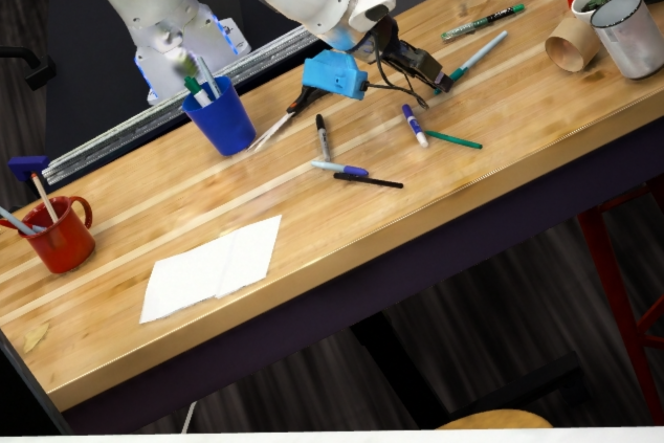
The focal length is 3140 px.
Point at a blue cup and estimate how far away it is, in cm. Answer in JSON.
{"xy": [230, 120], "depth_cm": 458.1}
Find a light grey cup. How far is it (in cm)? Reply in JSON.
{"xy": [621, 24], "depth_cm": 408.9}
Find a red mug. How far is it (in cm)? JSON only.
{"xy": [61, 251], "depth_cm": 457.0}
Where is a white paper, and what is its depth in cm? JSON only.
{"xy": [233, 264], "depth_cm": 433.2}
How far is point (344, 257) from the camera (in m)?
4.220
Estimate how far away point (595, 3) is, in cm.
427.1
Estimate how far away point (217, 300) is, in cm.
428.0
